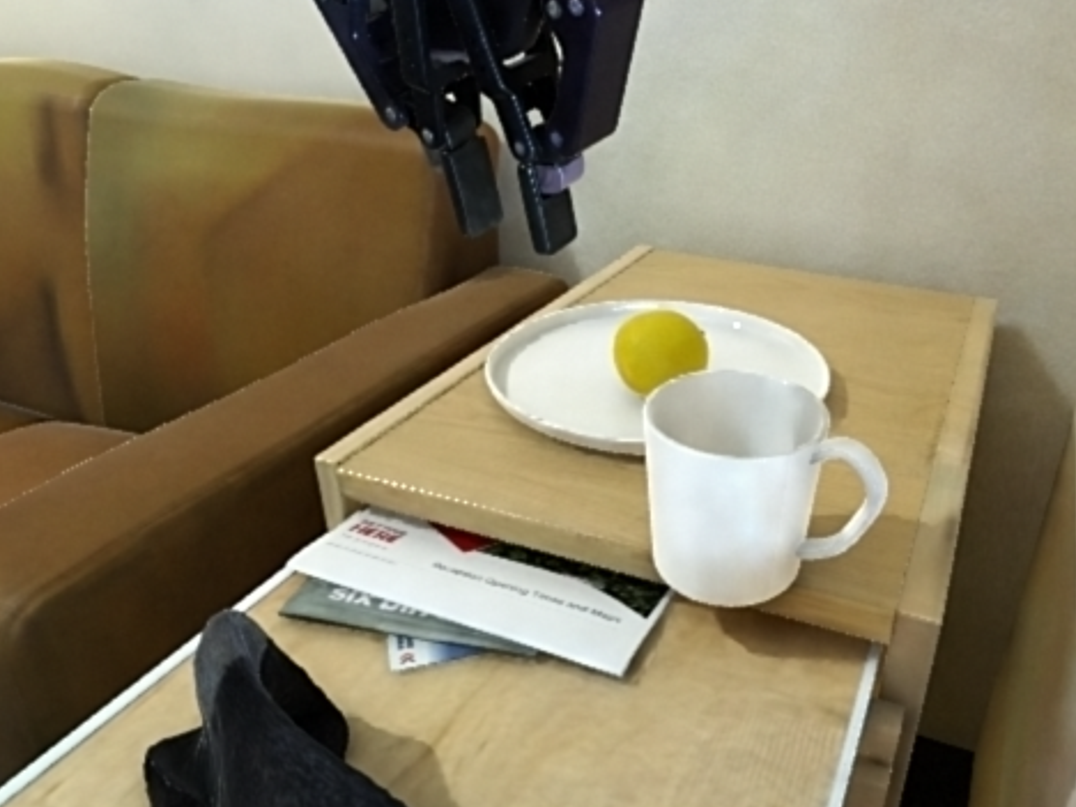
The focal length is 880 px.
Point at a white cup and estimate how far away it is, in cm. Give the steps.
Pixel: (732, 546)
Edges: (648, 493), (884, 476)
Apparent size = √((884 - 648)² + (493 - 476)²) = 237 px
Actual size ≈ 11.8 cm
Depth = focal length · actual size / apparent size = 880 · 11.8 / 237 = 43.8 cm
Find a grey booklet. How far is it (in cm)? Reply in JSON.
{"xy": [343, 610], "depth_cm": 49.8}
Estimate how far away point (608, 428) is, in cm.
62.4
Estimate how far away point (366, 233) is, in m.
0.988
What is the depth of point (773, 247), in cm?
100.4
